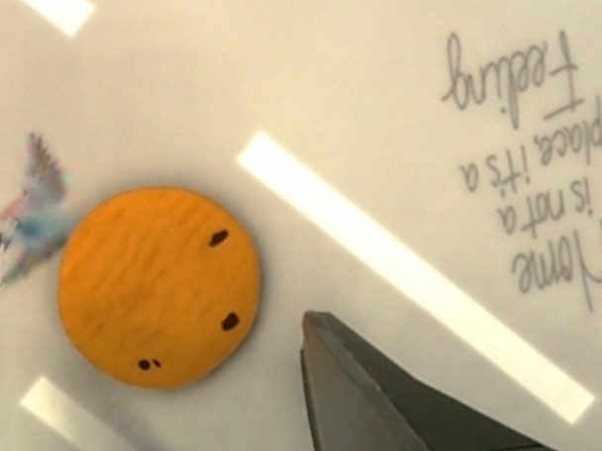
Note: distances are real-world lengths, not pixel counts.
Q1. How far is the point at [527, 394] away from the point at [264, 422]? Use a full sentence.
A1. The segment joining the point at [527, 394] and the point at [264, 422] has a length of 5.7 cm.

Q2. Please identify which of the point at [527, 443] and the point at [458, 246] is nearest the camera. Use a full sentence.
A2. Weighing the point at [527, 443] against the point at [458, 246] for camera distance, the nearer is the point at [527, 443].

Q3. How far back from the lens is the point at [349, 25]? Use a full sentence.
A3. Relative to the camera, the point at [349, 25] sits at a depth of 17.9 cm.

Q4. distance camera the point at [527, 394]
Use a full sentence.
A4. From the viewpoint of this photo, the point at [527, 394] is 19.1 cm away.

Q5. What is the depth value of the point at [264, 422]? Use a full sentence.
A5. By my estimate, the point at [264, 422] is 18.4 cm from the camera.

Q6. How far do you reckon the point at [527, 443] is from the point at [15, 15]? Use a full sentence.
A6. The point at [527, 443] and the point at [15, 15] sit about 13.3 cm from each other.

